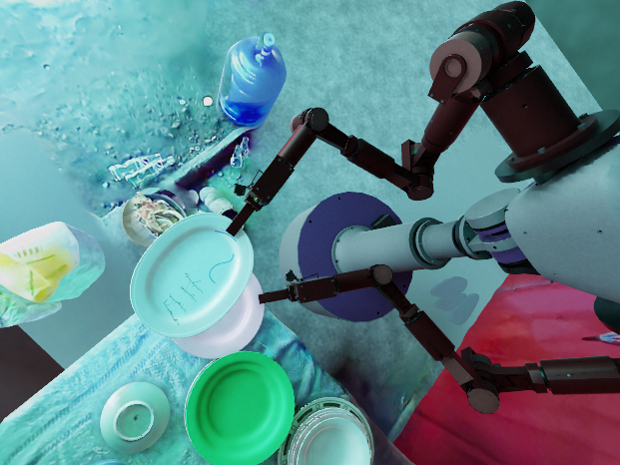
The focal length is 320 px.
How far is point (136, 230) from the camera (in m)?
1.36
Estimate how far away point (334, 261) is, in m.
1.32
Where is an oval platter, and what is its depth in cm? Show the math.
Position in the image: (181, 285)
Opposite edges: (143, 324), (232, 235)
Size in the image = sqrt((232 - 143)^2 + (324 - 235)^2) = 126 px
Actual size: about 23.6 cm
Depth = focal length * actual size / size in the image = 320 * 23.6 / 126 = 59.9 cm
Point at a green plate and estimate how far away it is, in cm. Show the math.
Position in the image: (254, 397)
Opposite edges: (186, 408), (294, 408)
Size in the image = 294 - 186 = 108 px
Actual size: about 23.9 cm
Depth = focal length * actual size / size in the image = 320 * 23.9 / 108 = 70.8 cm
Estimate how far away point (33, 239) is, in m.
0.93
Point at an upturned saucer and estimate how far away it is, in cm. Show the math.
Position in the image: (132, 414)
Opposite edges: (112, 395), (157, 440)
Size in the image = sqrt((157 - 112)^2 + (440 - 395)^2) = 64 px
Actual size: about 13.6 cm
Depth = focal length * actual size / size in the image = 320 * 13.6 / 64 = 68.0 cm
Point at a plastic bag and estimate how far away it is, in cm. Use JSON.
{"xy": [41, 256], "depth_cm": 92.4}
